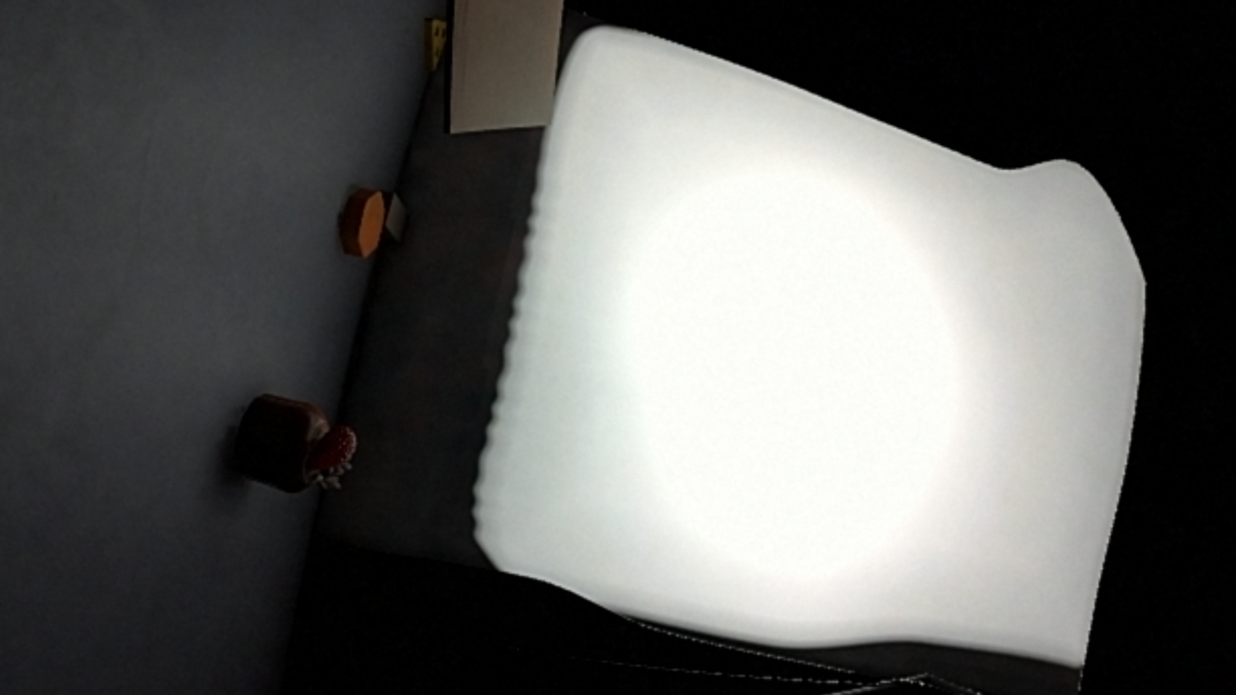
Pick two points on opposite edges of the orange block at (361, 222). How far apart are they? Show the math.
Actual size ≈ 5.0 cm
Edges: (354, 256), (369, 190)
Apparent size = √((369 - 354)² + (256 - 190)²) = 68 px
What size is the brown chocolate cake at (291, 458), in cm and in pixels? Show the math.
Actual size ≈ 5.6 cm
Edges: (284, 491), (304, 402)
Apparent size = √((304 - 284)² + (491 - 402)²) = 91 px
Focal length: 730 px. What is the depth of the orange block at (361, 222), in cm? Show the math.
Depth = focal length · actual size / apparent size = 730 · 5.0 / 68 = 53.7 cm
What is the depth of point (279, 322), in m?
0.437
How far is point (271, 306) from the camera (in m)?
0.420
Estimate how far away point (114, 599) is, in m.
0.299
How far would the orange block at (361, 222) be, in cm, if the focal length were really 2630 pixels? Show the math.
Depth = focal length · actual size / apparent size = 2630 · 5.0 / 68 = 193.4 cm
